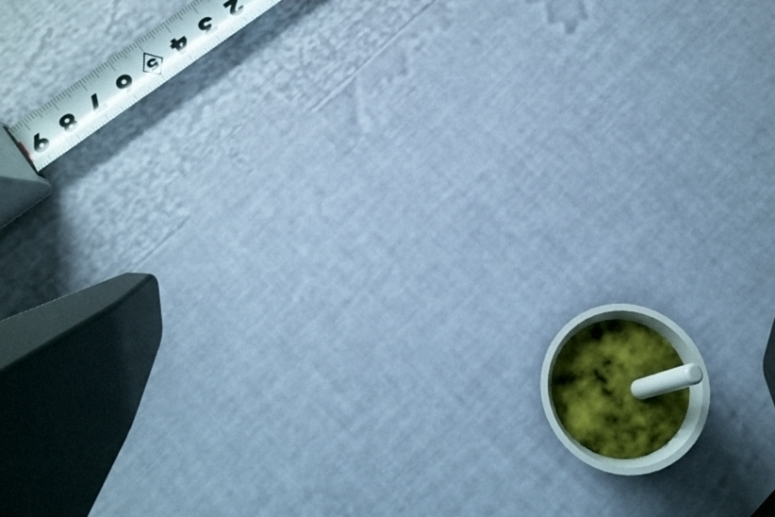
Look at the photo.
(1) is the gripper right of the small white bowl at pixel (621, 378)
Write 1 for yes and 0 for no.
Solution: 0
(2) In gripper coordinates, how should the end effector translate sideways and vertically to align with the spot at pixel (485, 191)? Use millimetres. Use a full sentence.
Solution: Aligning the claw with the spot at pixel (485, 191) in the gripper frame takes 11 millimetres to the right and 23 millimetres down.
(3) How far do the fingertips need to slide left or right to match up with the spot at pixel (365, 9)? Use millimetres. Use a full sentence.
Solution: Measured left/right from the fingertips, the spot at pixel (365, 9) sits 25 millimetres to the left.
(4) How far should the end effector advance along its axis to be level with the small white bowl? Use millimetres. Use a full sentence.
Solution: To be level with the small white bowl, the gripper must still advance 69 millimetres.
